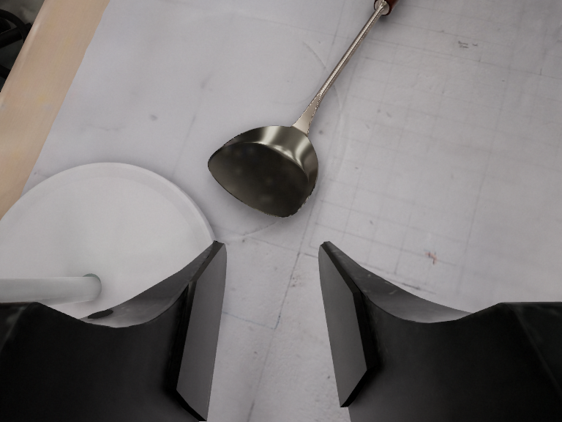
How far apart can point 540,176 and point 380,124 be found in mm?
131

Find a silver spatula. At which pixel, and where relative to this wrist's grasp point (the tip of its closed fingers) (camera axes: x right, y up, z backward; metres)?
[249, 162], offset (-0.021, 0.052, -0.117)

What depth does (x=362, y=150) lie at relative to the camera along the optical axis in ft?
0.890

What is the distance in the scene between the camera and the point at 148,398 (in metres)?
0.066

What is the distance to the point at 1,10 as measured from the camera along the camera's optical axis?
3.301ft

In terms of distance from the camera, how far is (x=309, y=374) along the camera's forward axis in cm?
24.3

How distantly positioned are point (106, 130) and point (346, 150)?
0.218m

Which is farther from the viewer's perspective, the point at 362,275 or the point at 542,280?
the point at 542,280

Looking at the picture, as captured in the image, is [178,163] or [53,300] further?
[178,163]

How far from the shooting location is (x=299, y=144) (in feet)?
0.895

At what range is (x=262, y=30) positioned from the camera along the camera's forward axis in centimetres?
30.1

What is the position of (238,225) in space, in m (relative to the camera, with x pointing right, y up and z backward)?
(-0.035, -0.012, -0.269)

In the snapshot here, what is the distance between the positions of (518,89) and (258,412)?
1.091 feet

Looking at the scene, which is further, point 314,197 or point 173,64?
point 173,64

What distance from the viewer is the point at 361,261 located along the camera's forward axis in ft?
0.836

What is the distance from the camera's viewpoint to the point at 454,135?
26.7 centimetres

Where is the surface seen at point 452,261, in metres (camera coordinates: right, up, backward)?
(0.133, -0.039, -0.249)

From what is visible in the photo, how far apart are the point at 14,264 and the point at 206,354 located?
0.253 meters
